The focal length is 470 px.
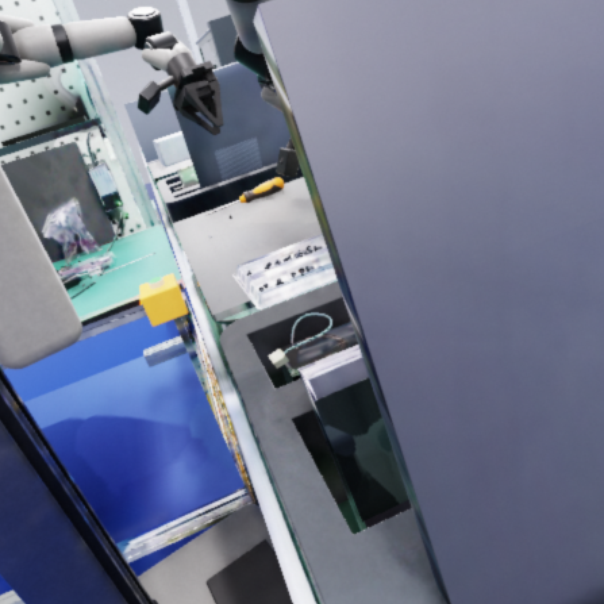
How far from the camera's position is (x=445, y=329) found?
18.0 cm

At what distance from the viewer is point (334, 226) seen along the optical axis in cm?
16.5

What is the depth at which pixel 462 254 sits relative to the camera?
0.18 meters

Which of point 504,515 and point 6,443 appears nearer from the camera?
point 504,515

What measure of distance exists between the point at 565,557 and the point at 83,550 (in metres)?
0.62

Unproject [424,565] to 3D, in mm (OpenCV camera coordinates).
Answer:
(56, 122, 221)

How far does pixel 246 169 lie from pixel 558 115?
103.7cm

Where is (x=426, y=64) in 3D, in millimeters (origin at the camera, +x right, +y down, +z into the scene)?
(42, -82, 165)

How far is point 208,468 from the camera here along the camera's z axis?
1501 mm

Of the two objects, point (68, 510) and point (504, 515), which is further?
point (68, 510)

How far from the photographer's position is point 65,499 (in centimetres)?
58.7

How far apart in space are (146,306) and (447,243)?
69.4 cm

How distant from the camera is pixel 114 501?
145.9cm

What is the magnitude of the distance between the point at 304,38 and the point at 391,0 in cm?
3.2

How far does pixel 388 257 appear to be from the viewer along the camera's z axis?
171 mm

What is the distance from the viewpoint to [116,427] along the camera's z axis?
5.912ft

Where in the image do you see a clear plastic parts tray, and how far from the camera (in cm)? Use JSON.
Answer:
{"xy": [322, 260], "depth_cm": 52.6}
